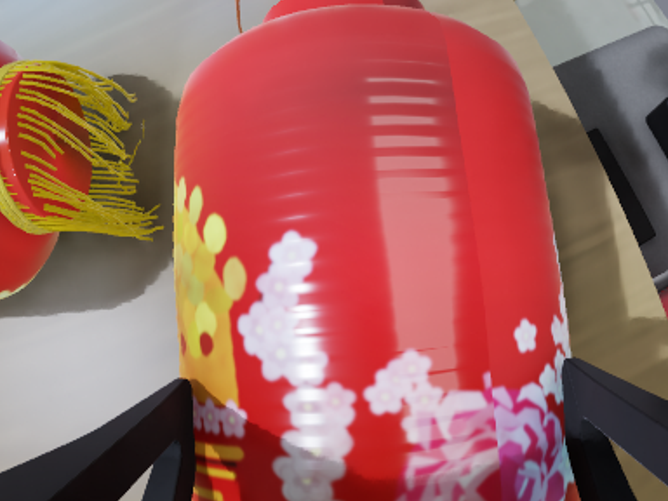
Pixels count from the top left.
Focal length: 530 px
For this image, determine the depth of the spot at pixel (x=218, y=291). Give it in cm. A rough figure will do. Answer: 11 cm
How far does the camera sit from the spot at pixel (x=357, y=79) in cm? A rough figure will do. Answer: 10 cm
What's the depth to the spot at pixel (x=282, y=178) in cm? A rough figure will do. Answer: 10 cm
